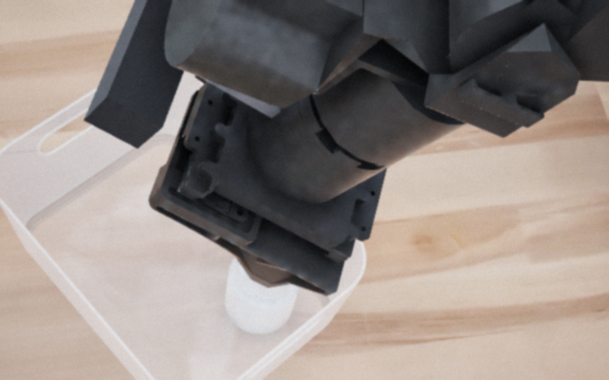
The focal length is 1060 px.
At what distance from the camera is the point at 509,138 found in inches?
29.23

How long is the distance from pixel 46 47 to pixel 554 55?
0.475 meters

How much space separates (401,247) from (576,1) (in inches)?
14.53

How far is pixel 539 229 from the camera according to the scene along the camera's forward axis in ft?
2.330

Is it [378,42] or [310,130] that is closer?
[378,42]

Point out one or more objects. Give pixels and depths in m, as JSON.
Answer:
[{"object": "white pill bottle", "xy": [241, 306], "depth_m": 0.620}]

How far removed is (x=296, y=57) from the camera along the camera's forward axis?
0.378m

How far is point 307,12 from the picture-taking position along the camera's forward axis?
0.365m

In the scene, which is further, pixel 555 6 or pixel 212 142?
pixel 212 142

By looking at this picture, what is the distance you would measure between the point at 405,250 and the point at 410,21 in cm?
33.3

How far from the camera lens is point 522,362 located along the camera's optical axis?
66.4 cm

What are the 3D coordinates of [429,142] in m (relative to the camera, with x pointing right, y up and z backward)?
(0.050, 0.019, -0.419)

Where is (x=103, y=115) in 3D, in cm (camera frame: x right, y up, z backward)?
(-8.0, 3.0, -42.1)

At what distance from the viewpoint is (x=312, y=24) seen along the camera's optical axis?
370mm

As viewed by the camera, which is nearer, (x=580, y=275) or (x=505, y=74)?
(x=505, y=74)

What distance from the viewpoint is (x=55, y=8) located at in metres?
0.751

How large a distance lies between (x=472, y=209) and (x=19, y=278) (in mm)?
297

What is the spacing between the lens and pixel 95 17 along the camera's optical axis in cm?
75.1
